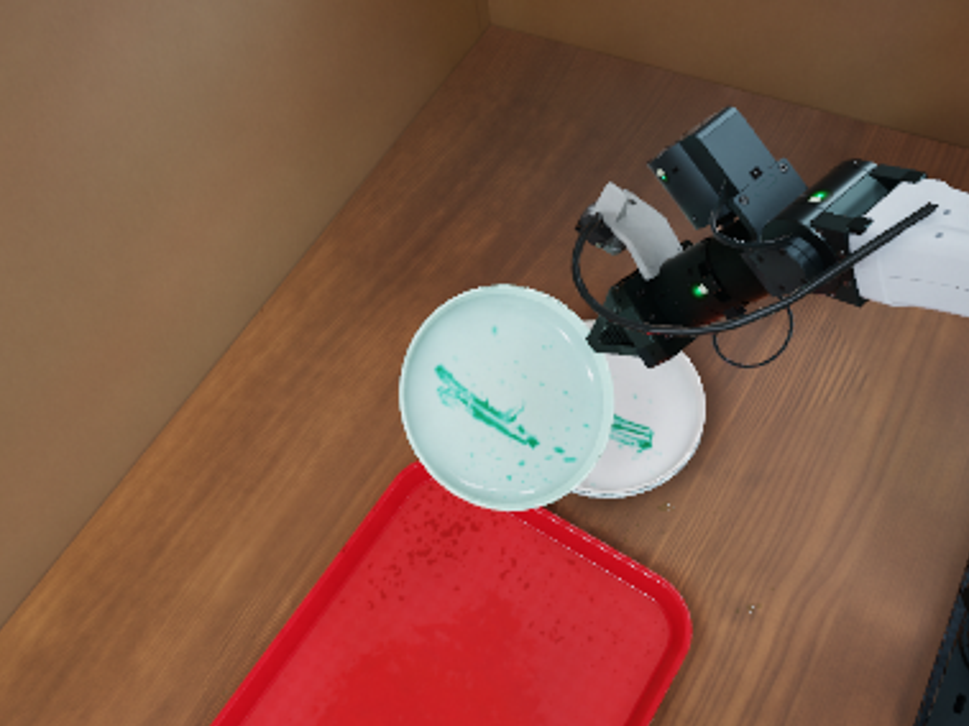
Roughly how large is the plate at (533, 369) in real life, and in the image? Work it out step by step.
True size ≈ 18.5 cm
Edge pixels: (506, 286), (506, 511)
Size in pixels = 511 - 286 = 225 px
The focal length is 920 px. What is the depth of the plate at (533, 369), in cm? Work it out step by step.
Depth = focal length × true size / size in pixels = 920 × 18.5 / 225 = 75.6 cm
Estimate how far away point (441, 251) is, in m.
1.07
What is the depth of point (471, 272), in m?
1.04
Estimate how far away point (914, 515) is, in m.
0.81
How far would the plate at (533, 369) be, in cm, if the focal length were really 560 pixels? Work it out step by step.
Depth = focal length × true size / size in pixels = 560 × 18.5 / 225 = 46.0 cm
